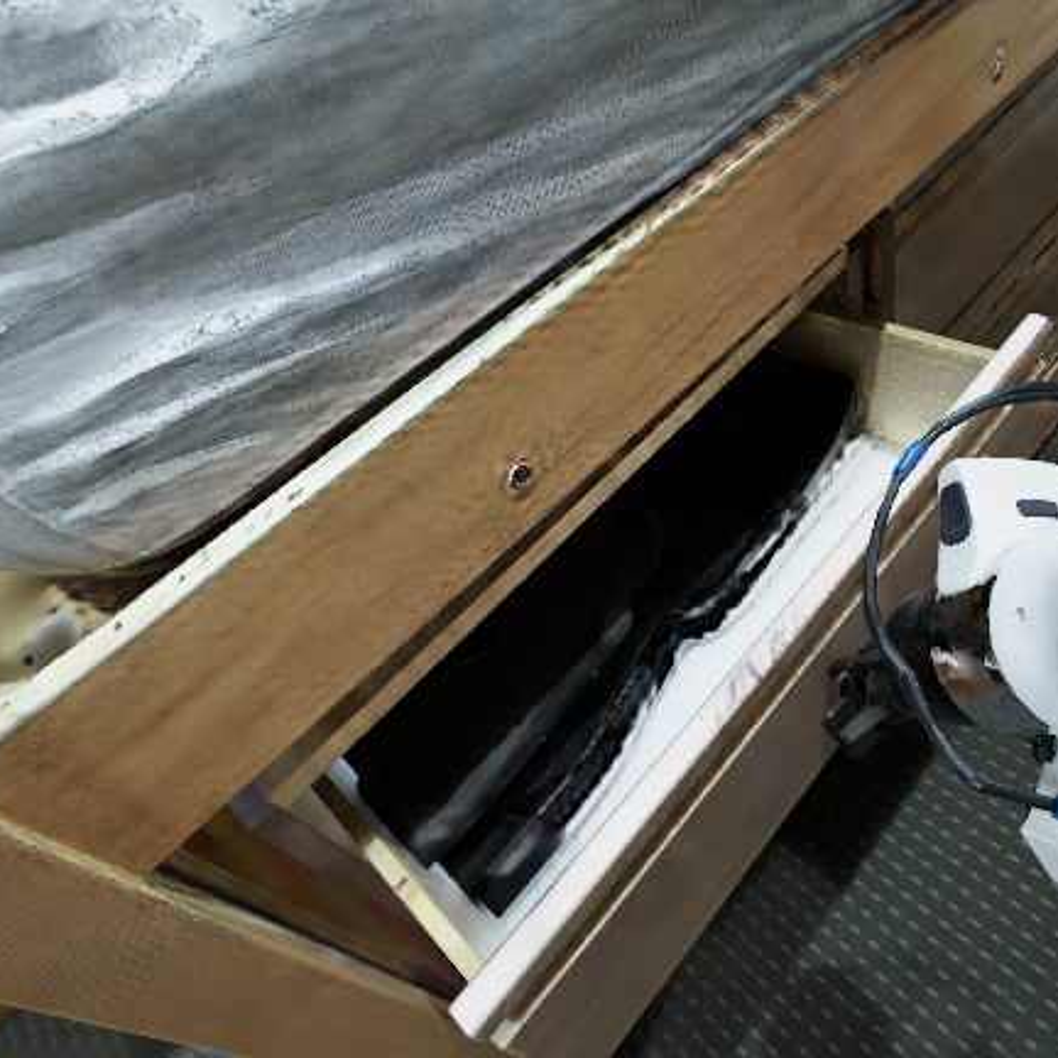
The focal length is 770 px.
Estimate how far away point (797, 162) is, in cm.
48.0
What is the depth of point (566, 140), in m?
0.371
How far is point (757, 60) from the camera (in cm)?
43.4
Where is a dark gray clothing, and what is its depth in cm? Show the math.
Position in the image: (517, 674)
Endpoints: (387, 829), (658, 518)
Size in pixels = √((658 − 387)² + (829 − 518)²) = 413 px
Real size ≈ 29.8 cm
Distance from the camera = focal length × real size / size in pixels = 770 × 29.8 / 413 = 55.6 cm
